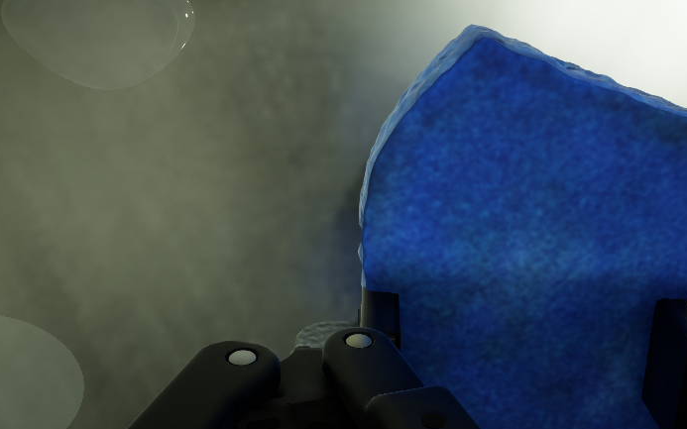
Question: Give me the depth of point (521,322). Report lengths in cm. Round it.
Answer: 15 cm

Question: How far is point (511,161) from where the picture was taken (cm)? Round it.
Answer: 13 cm

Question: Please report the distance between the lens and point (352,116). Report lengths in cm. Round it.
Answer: 20 cm

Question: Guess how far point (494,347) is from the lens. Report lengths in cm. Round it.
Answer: 15 cm

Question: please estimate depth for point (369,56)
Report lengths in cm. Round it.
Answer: 19 cm

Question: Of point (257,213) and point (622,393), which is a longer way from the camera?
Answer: point (257,213)

